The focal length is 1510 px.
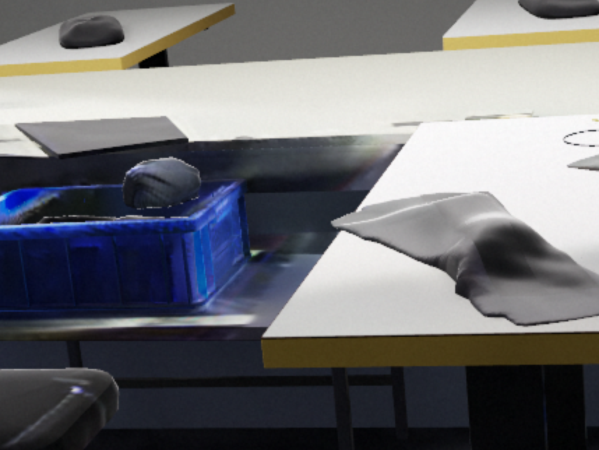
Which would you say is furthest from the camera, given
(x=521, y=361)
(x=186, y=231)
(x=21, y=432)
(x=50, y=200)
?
(x=50, y=200)

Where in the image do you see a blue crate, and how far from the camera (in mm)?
(35, 263), 2851 mm

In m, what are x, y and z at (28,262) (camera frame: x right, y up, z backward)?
(-0.508, -0.070, -2.854)

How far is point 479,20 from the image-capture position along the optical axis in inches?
168.91

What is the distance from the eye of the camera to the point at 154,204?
3011 mm

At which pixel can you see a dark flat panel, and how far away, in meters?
(63,147), 3.100 meters

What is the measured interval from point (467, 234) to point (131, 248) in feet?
3.332

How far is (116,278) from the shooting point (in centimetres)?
282.0

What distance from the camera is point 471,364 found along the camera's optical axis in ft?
5.559

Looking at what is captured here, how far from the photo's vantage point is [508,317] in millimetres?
1717

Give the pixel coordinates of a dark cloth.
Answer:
[176,175]

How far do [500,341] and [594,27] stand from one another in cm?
241.4

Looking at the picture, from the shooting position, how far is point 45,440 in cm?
234.2

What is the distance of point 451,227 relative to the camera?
202.9cm

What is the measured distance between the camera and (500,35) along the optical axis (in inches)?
156.93

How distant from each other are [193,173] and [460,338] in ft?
4.702

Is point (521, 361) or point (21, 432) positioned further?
point (21, 432)

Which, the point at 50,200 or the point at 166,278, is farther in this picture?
the point at 50,200

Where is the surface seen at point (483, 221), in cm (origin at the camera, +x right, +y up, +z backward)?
(23.8, 0.5, -194.8)

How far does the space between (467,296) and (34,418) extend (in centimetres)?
90.5
